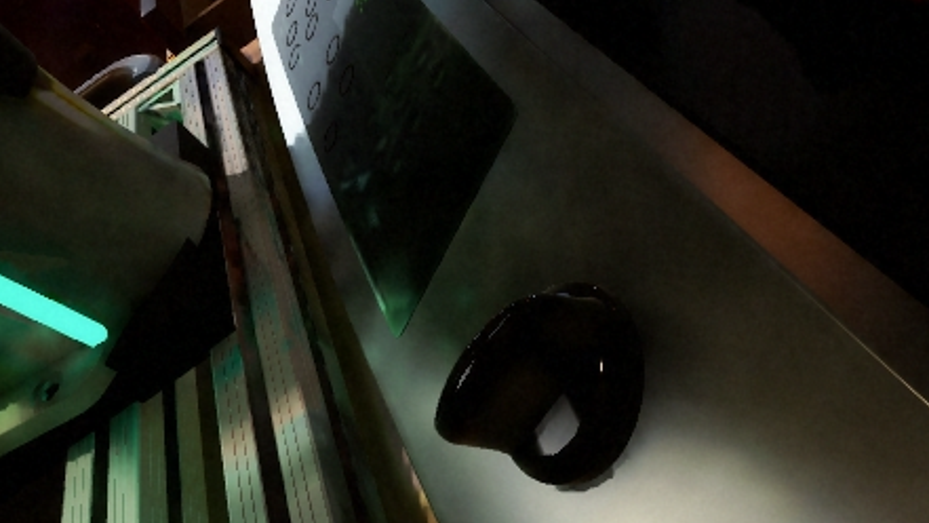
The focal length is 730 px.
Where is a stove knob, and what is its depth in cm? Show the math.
Location: (569, 412)
Edge pixels: (514, 463), (593, 285)
Size in pixels = √((593 − 514)² + (463 − 285)²) = 195 px
Physical size ≈ 4.5 cm
Distance from the camera = focal length × physical size / size in pixels = 730 × 4.5 / 195 = 16.8 cm
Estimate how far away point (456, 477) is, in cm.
20.2
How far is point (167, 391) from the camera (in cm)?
35.3
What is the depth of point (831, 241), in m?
0.133
